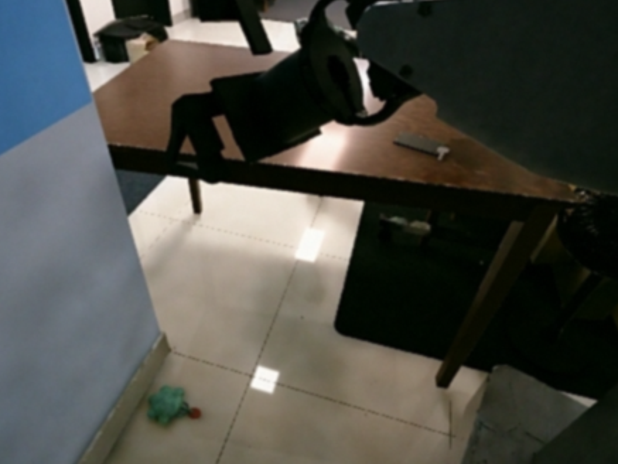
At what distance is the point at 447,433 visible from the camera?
114.5 centimetres

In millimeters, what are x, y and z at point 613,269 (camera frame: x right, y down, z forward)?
(718, 88, 956)

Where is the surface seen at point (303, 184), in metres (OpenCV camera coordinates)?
(-0.013, -0.100, 0.828)

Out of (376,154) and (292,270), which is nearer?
(376,154)

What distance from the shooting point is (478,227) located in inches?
73.77

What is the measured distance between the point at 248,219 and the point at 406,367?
923 millimetres

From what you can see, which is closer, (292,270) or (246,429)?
(246,429)

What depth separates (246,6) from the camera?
297 millimetres

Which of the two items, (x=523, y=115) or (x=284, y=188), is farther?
(x=284, y=188)

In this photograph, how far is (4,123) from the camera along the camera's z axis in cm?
55.5

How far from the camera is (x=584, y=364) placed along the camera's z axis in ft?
4.355

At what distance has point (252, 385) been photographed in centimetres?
120.3

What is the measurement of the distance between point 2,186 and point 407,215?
1.622m

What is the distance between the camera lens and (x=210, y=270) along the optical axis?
5.059ft

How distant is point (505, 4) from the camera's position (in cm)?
17.7

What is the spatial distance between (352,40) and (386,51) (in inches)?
53.30

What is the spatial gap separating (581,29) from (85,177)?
788mm
